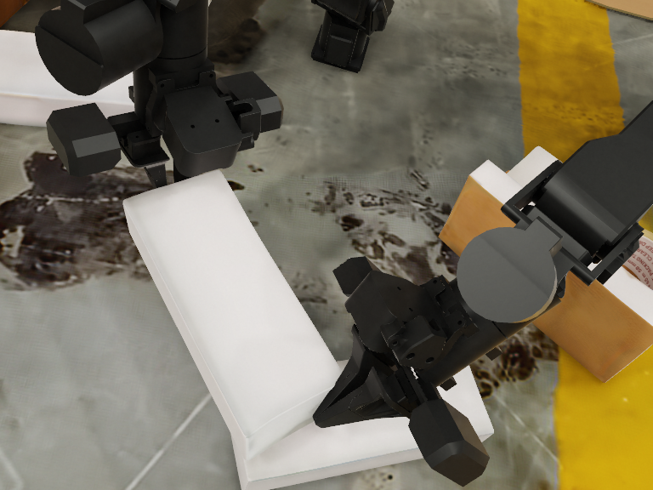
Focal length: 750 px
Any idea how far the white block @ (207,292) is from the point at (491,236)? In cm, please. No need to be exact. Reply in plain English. About 25cm.
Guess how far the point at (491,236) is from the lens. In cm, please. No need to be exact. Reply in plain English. Close to 45cm.
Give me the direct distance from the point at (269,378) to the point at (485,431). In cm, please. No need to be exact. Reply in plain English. ~21cm
